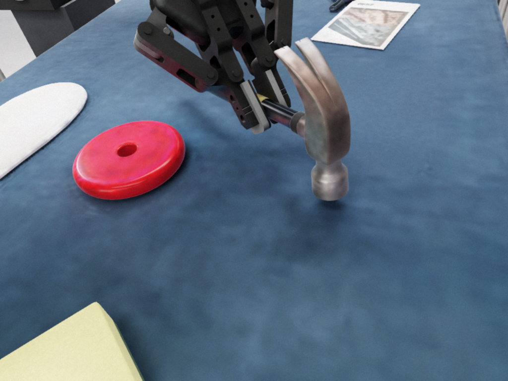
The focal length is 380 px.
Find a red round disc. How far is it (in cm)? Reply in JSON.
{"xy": [96, 167], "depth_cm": 31.6}
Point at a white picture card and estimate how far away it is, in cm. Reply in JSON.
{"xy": [377, 33], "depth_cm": 45.9}
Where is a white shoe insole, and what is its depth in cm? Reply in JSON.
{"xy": [46, 109], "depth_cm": 40.6}
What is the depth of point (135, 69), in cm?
47.8
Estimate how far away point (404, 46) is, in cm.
43.3
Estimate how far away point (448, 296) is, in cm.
21.5
